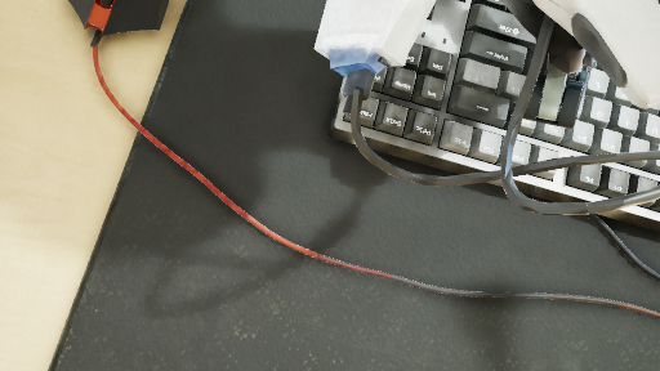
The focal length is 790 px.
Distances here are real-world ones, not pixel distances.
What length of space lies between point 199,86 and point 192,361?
0.17 meters

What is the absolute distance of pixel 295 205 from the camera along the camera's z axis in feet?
1.65

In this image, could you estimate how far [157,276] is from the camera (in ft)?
1.60

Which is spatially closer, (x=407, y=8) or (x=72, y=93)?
(x=407, y=8)

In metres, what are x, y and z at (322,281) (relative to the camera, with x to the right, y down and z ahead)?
(-0.004, 0.061, 0.499)

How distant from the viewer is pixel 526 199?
303 millimetres

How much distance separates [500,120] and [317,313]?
16.7cm

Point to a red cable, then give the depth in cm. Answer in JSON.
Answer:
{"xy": [404, 280], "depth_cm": 50.3}

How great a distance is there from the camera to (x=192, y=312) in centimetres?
48.7

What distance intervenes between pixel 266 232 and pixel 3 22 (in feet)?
0.70

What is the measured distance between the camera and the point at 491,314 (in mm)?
510

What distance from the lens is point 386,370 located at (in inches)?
19.60

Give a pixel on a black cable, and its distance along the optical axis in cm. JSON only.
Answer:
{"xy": [641, 267], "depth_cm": 52.3}

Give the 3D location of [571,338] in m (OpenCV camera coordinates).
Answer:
(0.158, 0.100, 0.515)

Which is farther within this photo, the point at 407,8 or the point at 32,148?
the point at 32,148

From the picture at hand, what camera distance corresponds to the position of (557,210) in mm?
293

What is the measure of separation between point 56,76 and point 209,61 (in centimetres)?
9.7

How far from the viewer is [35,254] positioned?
48.4 centimetres
